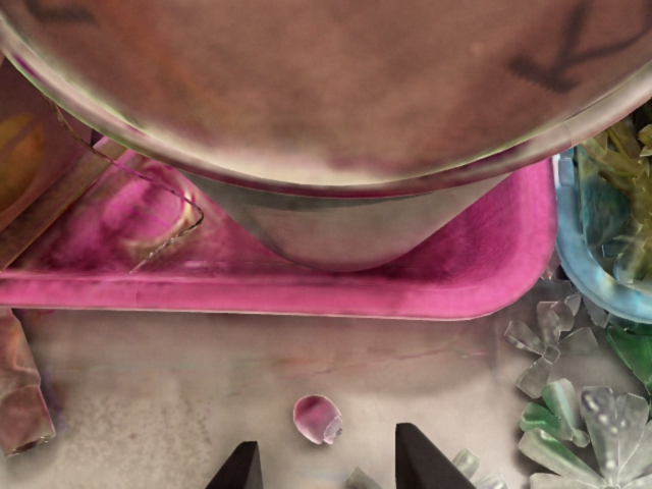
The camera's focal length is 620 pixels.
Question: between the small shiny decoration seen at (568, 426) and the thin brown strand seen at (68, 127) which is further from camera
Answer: The small shiny decoration

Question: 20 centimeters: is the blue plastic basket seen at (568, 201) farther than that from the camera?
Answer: No

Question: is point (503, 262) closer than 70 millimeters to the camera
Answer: No

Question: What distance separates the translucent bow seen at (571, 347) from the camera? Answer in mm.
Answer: 129 millimeters

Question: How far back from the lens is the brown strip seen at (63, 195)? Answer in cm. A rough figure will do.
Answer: 12 centimeters

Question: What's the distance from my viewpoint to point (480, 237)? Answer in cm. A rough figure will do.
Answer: 13 centimeters

